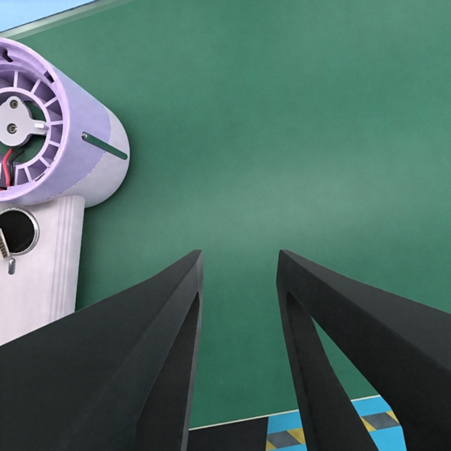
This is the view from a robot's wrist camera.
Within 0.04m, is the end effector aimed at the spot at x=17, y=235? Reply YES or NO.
NO
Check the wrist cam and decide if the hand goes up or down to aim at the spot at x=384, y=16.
up
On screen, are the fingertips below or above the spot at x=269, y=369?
above
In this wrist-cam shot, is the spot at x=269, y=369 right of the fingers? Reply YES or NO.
YES
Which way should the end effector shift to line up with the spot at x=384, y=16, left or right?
right
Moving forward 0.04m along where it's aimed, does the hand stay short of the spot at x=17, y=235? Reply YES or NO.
NO
